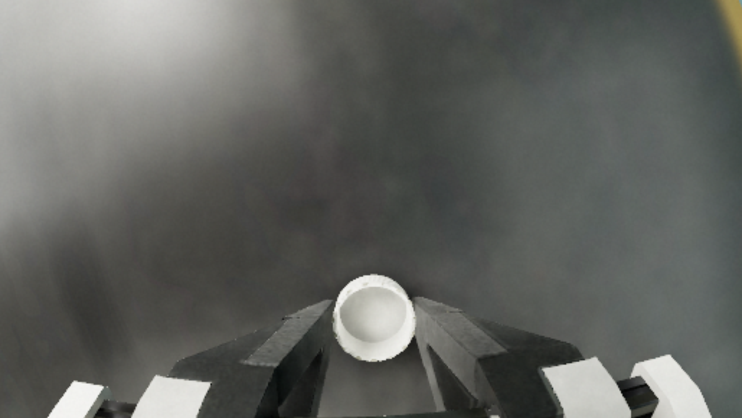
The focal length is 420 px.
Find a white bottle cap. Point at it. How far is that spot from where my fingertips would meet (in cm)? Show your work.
Where the fingertips would meet: pixel (373, 305), depth ~ 15.9 cm
White bottle cap: pixel (360, 326), depth ~ 16.4 cm
Ahead = object depth - fingertip depth = 16.4 - 15.9 = 0.5 cm
Right of the fingertips ~ -0.5 cm
Down from the fingertips ~ 1.0 cm
Distance = sqrt(ahead**2 + right**2 + down**2) = sqrt(0.5**2 + (-0.5)**2 + 1.0**2) = 1.2 cm
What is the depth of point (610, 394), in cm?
6.7
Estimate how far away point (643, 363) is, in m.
0.080
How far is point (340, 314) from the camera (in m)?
0.164
